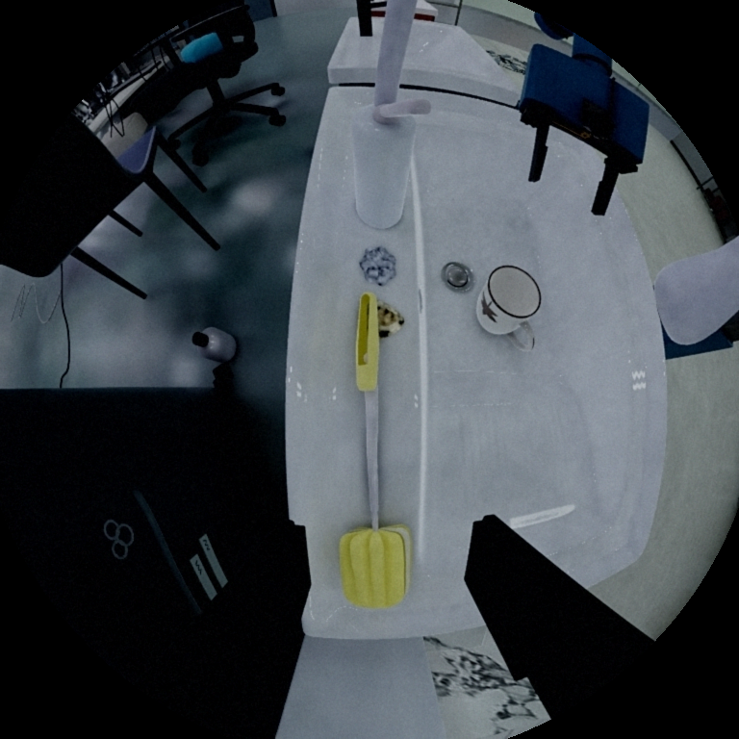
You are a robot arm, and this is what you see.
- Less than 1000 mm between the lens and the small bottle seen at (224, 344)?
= yes
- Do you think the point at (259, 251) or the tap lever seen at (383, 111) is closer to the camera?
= tap lever seen at (383, 111)
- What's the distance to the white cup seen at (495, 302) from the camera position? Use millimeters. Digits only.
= 301
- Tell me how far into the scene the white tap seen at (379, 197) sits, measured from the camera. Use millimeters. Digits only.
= 200
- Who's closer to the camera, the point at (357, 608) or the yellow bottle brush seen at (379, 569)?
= yellow bottle brush seen at (379, 569)
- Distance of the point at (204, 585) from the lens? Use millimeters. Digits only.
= 237
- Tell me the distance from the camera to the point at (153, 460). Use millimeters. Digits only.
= 253
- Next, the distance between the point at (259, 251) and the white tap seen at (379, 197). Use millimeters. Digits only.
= 686
